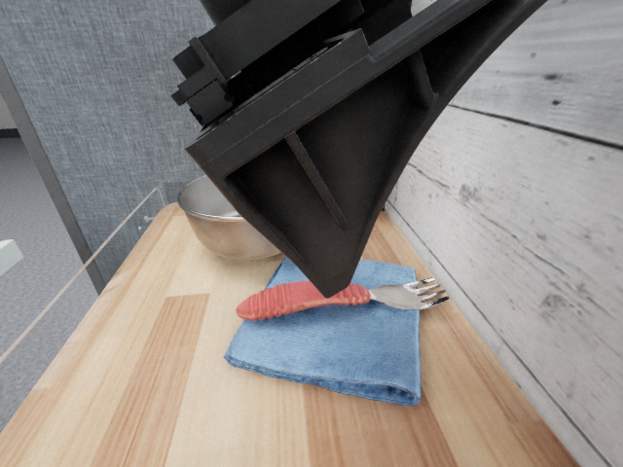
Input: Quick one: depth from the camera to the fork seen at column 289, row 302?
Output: approximately 17.9 cm
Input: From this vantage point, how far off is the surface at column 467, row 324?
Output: approximately 19.0 cm
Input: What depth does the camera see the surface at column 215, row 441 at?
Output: approximately 13.3 cm
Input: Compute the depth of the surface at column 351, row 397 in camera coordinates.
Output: approximately 15.0 cm
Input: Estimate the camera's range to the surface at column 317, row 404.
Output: approximately 14.7 cm
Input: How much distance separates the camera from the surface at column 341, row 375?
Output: approximately 15.0 cm
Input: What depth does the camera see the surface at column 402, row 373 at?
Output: approximately 15.1 cm
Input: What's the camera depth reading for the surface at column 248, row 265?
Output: approximately 24.7 cm
